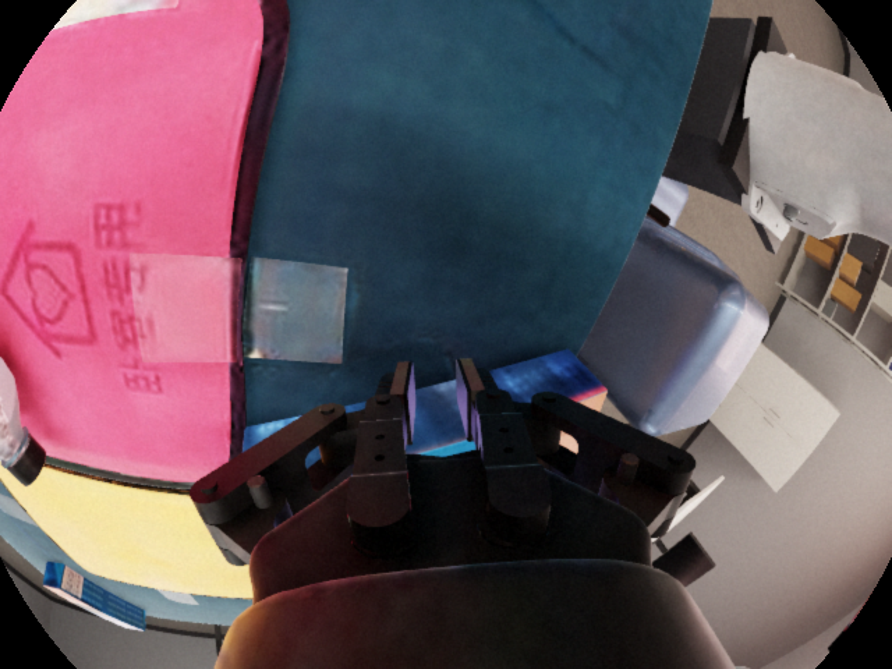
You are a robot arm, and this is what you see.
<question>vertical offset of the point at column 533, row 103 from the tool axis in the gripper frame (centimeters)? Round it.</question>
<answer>up: 13 cm</answer>
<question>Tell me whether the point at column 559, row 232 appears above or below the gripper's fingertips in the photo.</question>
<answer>above</answer>
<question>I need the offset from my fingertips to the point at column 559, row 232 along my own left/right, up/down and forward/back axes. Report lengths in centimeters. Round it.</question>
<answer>right: 7 cm, up: 7 cm, forward: 3 cm</answer>
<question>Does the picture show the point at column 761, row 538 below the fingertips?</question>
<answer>yes</answer>
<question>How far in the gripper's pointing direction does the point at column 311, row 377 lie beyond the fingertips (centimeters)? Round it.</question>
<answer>2 cm</answer>
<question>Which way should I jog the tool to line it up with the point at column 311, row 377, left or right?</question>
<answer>left</answer>
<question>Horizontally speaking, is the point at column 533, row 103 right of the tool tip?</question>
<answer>yes</answer>
